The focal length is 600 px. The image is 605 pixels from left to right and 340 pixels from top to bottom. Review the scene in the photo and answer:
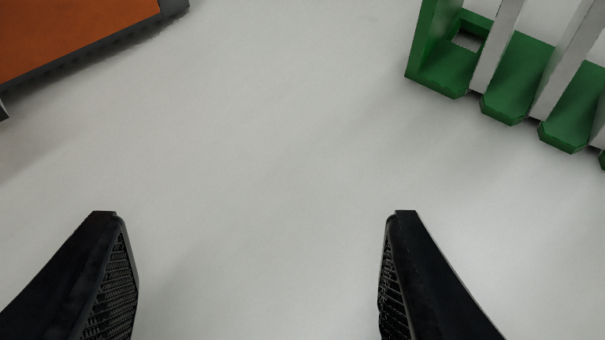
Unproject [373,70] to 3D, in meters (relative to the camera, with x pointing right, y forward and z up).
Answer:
(0.022, 0.184, 0.031)

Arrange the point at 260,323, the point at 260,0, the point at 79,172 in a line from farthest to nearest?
the point at 260,0, the point at 79,172, the point at 260,323

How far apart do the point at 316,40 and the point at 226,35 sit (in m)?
0.029

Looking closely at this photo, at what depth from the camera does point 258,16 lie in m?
0.195

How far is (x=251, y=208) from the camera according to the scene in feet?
0.529

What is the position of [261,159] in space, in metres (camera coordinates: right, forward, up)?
(-0.012, 0.169, 0.003)

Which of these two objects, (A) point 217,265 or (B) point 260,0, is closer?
(A) point 217,265

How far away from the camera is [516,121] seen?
0.172 meters

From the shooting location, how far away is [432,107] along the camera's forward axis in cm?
17.7

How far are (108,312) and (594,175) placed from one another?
13.2cm

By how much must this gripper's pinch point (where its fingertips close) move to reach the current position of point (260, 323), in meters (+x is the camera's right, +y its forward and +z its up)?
(-0.001, 0.024, -0.022)

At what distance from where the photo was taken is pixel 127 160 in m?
0.168

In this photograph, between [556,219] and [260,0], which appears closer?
[556,219]

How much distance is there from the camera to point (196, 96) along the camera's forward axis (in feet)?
0.588

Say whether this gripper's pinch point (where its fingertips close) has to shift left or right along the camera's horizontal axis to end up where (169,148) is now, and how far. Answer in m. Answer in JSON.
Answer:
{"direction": "left", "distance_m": 0.029}

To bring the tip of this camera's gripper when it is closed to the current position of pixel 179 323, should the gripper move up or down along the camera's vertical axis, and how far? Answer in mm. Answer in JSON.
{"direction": "down", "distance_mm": 22}

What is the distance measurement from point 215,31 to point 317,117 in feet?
0.152

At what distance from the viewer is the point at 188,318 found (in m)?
0.147

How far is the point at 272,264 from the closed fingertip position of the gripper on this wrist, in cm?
3.3

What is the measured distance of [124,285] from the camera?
117mm

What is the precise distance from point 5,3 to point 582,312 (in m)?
0.164

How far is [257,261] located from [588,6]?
10.0 centimetres

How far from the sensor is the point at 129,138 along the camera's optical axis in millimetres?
172

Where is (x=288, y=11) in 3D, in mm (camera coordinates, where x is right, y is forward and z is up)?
(-5, 196, 52)

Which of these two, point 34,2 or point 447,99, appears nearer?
point 34,2

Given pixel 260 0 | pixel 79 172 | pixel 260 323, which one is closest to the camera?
pixel 260 323

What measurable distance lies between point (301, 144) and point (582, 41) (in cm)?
7.6
